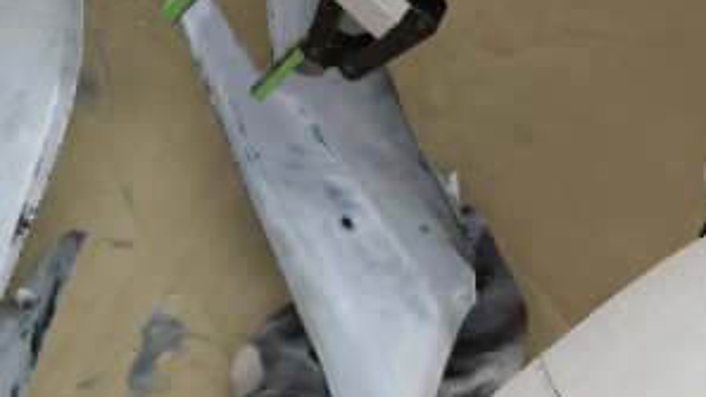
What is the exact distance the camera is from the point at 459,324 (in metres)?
2.12

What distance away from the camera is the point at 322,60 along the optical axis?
2.00 m

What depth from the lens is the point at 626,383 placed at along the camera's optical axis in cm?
145.1

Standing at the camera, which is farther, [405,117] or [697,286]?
[405,117]

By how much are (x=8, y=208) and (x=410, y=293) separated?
0.22 m

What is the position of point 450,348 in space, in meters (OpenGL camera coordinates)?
(0.051, -0.079, -2.105)

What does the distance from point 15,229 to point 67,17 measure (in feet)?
0.42

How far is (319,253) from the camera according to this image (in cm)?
208.5

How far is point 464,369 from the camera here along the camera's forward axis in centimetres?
211.1

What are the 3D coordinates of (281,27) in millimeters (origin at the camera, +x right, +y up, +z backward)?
(-40, 96, -2228)

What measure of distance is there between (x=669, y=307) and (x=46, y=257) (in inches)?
25.45

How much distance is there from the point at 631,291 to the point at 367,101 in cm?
75.9

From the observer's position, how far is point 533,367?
1490 millimetres

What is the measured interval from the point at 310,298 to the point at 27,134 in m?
0.19

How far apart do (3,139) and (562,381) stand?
0.74 meters

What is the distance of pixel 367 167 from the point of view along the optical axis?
2.16 m

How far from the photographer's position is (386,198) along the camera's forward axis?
2148 millimetres

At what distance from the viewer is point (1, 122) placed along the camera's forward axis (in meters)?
2.16

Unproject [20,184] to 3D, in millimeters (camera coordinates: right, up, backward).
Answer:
(-178, 8, -2136)
